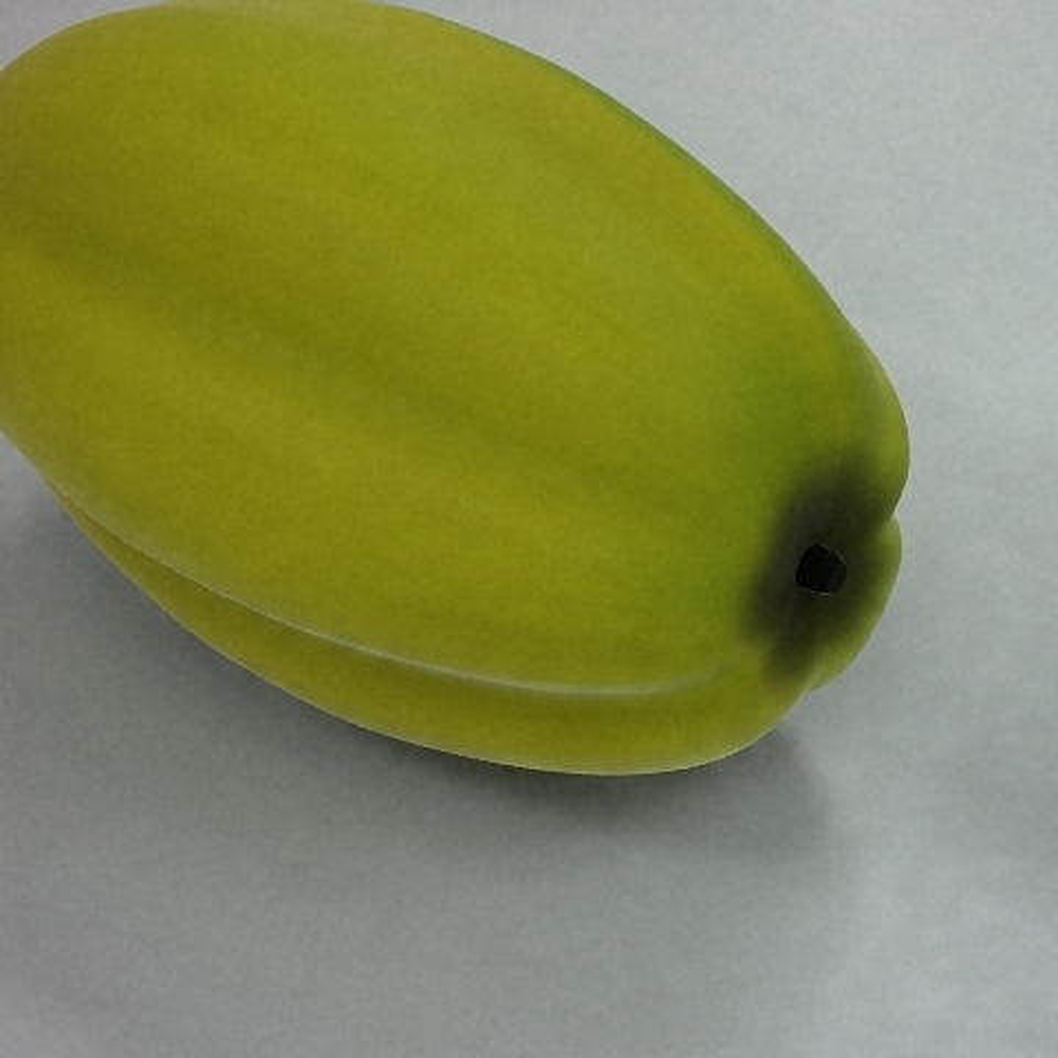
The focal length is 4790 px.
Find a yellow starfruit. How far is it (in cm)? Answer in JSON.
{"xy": [452, 256], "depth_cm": 40.9}
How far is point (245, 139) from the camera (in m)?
0.418
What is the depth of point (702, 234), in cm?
41.7
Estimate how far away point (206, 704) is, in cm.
45.9
